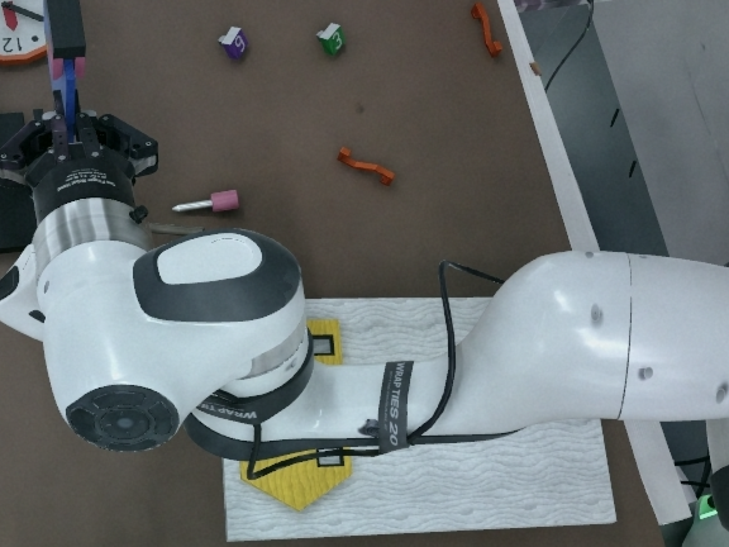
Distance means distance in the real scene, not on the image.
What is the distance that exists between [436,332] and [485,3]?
1.521ft

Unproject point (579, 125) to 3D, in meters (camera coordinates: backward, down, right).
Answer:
(-2.393, -0.274, 0.399)

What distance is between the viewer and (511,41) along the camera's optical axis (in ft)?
4.97

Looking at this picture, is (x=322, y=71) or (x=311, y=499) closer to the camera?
(x=311, y=499)

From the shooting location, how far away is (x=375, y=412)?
90.5 cm

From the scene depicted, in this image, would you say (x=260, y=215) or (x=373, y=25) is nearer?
(x=260, y=215)

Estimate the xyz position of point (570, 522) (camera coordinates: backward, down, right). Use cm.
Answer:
(-122.6, 23.7, 19.6)

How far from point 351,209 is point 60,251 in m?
0.56

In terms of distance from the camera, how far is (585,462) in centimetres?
125.2

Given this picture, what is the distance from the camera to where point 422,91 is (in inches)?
57.54

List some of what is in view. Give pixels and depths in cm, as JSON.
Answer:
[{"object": "hook", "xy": [386, 175], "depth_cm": 139.0}, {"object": "pink pin", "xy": [232, 199], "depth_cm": 133.8}]

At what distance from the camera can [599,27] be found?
246.5 centimetres

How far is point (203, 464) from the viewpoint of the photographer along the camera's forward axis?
1.25m

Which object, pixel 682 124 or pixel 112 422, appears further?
pixel 682 124

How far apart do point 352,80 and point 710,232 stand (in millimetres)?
977

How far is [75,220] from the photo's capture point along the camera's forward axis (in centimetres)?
88.4

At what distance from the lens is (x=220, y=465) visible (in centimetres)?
125.9

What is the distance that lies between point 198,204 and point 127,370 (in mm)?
562
